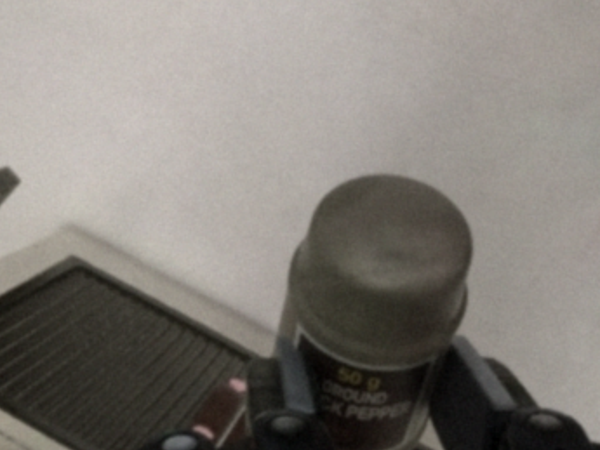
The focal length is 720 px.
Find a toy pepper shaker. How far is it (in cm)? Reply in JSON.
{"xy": [393, 233], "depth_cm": 13.4}
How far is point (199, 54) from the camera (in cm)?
59.0
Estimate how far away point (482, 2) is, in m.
0.517
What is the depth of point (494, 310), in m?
0.579
